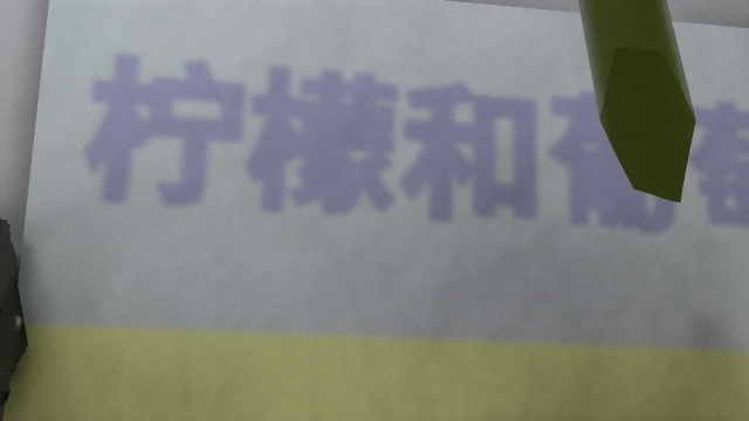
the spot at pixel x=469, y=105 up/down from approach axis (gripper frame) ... up: 1.4 cm
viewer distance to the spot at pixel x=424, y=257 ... 10.9 cm
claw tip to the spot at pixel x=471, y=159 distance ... 2.0 cm
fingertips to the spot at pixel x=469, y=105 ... 2.6 cm
